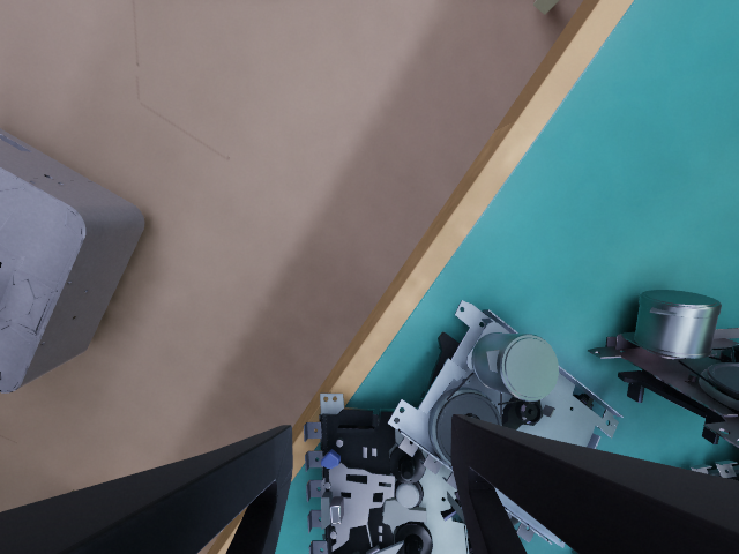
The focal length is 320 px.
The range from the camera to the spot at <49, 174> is 27.7 inches.
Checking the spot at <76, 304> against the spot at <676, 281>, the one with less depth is the spot at <676, 281>.
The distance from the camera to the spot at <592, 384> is 8.1 inches.
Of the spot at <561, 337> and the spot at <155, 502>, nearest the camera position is the spot at <155, 502>.
